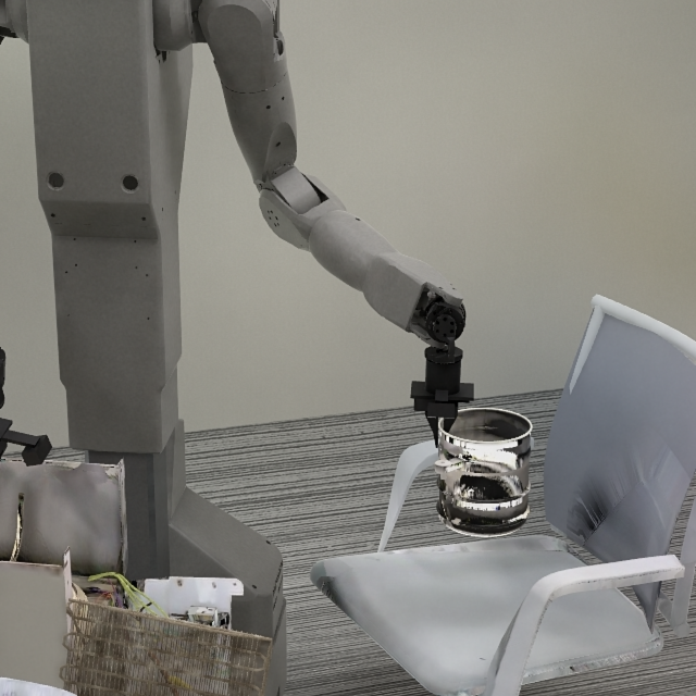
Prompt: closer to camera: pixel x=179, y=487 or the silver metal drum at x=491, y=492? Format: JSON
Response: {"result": "silver metal drum at x=491, y=492"}

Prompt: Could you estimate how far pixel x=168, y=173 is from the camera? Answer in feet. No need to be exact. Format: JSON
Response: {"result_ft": 9}

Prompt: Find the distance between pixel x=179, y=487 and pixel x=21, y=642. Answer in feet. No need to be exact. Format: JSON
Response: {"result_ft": 3}

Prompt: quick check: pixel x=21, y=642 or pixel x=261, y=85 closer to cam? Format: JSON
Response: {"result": "pixel x=21, y=642"}

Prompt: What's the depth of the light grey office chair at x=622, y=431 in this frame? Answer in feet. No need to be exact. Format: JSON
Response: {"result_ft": 10}

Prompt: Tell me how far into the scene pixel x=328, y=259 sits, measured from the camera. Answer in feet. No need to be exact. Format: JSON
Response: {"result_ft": 9}

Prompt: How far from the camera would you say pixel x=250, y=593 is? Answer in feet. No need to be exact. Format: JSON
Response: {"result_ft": 10}

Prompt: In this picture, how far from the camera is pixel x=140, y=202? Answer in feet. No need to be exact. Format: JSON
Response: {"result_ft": 9}

